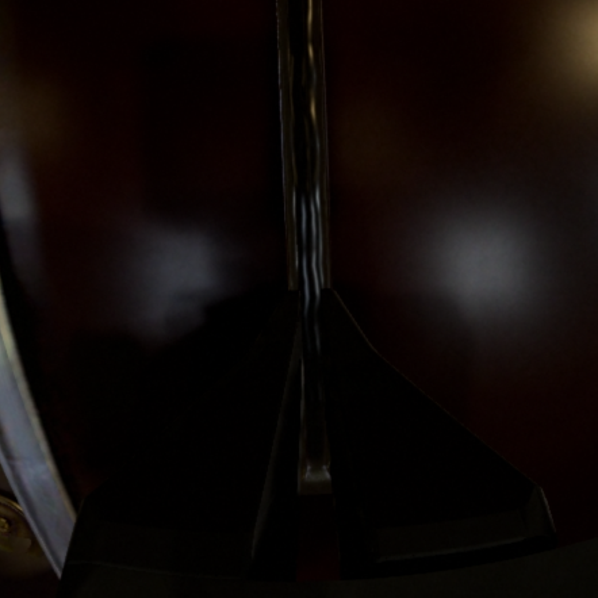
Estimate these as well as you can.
### Do you think point (8, 582) or point (348, 355) is closer to the camera?
Point (348, 355).

### Which object lies further away from the lens, point (222, 380) or point (184, 547)?
Point (222, 380).

### From where the camera stands, is point (48, 508) or point (10, 589) closer?
Point (48, 508).

### Give the 3D distance separating point (8, 582) and point (48, 508). Roughly is fine.
0.33 m.

### what is distance of point (402, 380) to the camera
Roughly is fine.
0.07 m.

### Estimate the true distance between point (10, 589) and point (402, 380). Roughly is fine.
0.46 m.

